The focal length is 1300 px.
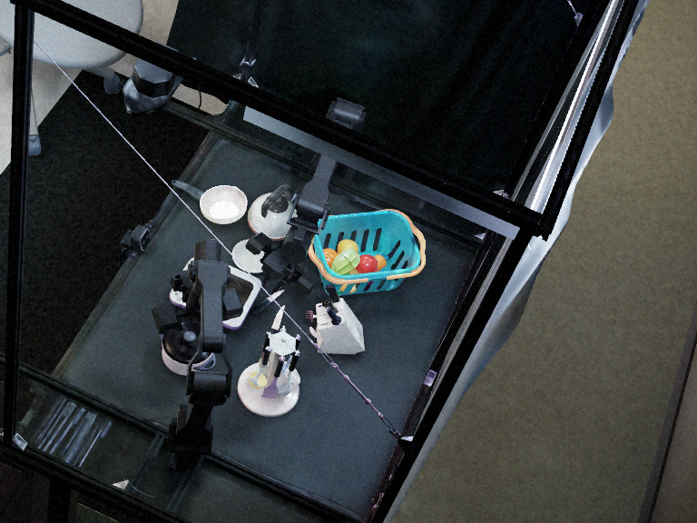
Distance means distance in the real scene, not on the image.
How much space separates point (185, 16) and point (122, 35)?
178.4 cm

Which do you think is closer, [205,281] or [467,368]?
[467,368]

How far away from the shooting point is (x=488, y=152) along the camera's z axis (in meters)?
3.301

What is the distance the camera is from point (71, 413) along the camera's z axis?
9.135 feet

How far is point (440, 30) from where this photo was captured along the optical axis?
314.1cm

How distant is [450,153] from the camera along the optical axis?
11.002 feet

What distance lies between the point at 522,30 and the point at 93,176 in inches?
66.25

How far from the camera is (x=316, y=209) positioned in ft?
9.377

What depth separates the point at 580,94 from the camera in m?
1.826

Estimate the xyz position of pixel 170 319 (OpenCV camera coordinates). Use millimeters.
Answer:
(-371, 120, 2710)

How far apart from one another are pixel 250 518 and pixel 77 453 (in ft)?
1.266

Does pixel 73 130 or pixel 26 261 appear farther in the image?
pixel 73 130

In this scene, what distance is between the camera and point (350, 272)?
312.1 centimetres

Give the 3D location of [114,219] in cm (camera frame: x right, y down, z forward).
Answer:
(-72.5, -13.1, 404.6)

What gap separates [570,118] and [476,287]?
97.5cm

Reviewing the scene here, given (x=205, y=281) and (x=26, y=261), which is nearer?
(x=205, y=281)

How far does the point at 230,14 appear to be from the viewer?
10.987 feet

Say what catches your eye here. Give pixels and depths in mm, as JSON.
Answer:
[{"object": "toy pan", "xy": [225, 197], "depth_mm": 3204}, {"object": "toy basket", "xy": [402, 226], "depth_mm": 3133}, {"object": "toy star fruit", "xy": [342, 261], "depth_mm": 3082}]
